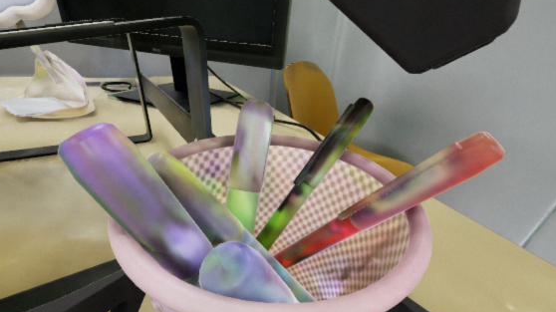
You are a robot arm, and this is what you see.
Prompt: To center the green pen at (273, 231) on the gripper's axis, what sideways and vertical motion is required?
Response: Right: 5 millimetres, up: 21 millimetres

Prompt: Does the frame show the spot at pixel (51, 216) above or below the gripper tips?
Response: Above

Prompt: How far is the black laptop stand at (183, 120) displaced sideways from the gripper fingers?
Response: Left: 63 millimetres

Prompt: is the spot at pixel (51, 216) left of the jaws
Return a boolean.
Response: True

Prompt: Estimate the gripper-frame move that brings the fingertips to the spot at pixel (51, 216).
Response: Left: 178 millimetres, down: 23 millimetres, forward: 90 millimetres

